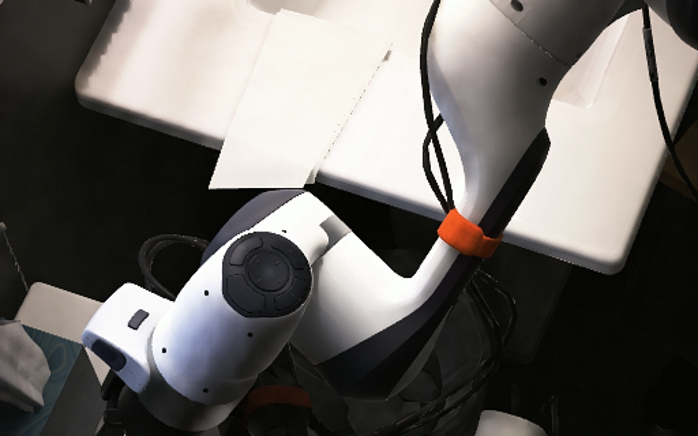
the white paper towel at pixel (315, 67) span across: 0.3 ft.
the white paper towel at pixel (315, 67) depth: 7.4 ft.
